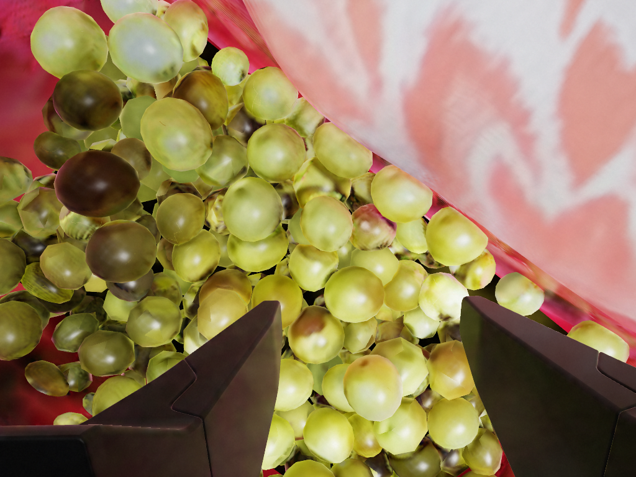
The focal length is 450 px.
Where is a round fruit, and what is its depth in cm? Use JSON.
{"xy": [364, 390], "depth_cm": 22.4}
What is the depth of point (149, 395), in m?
0.064
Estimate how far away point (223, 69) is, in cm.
23.8
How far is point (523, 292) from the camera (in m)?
0.256
